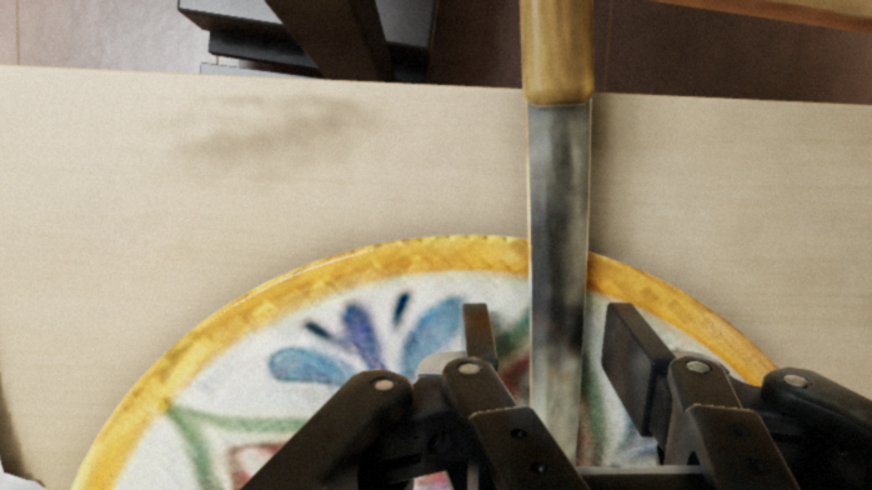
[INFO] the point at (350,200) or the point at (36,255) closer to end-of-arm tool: the point at (350,200)
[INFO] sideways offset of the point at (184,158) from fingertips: left: 11cm
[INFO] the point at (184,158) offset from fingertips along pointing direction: 3cm
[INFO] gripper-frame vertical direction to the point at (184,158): up
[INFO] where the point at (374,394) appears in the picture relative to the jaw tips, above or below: below
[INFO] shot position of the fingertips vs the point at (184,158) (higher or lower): lower
